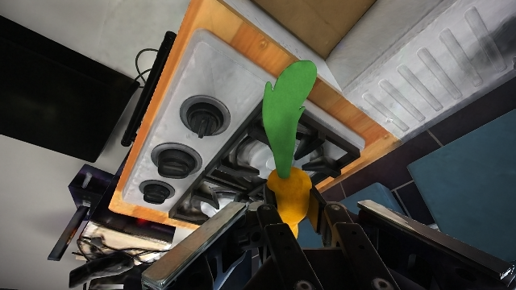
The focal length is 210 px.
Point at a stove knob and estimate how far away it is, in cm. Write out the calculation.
Location: (180, 163)
Edges: (158, 163), (195, 163)
Size in the image = 195 - 158 = 37 px
True size ~ 4.1 cm
Depth = focal length * true size / size in the image = 210 * 4.1 / 37 = 23.3 cm
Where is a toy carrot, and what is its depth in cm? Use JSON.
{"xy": [285, 122], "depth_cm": 13.9}
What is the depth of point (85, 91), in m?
0.718
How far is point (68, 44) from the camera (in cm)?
70.4
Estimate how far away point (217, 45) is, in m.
0.164
